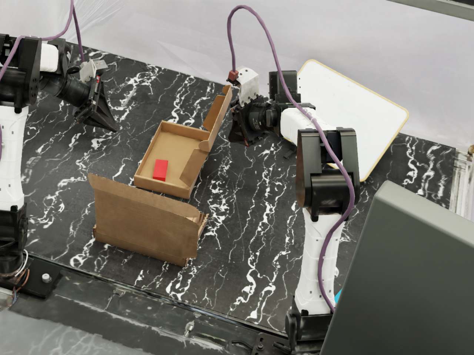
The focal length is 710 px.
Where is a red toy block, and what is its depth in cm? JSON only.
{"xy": [160, 175], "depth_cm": 162.5}
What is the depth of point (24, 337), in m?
1.315
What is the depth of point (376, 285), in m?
0.694
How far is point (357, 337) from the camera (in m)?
0.759
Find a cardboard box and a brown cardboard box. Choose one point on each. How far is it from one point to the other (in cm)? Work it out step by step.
Cardboard box: at (177, 183), depth ~ 163.3 cm
Brown cardboard box: at (146, 229), depth ~ 141.0 cm
Gap in the image plane ~ 9.9 cm
Depth gap = 163.3 - 141.0 = 22.3 cm
Total distance = sqrt(gap in the image plane**2 + depth gap**2) = sqrt(9.9**2 + 22.3**2) = 24.4 cm
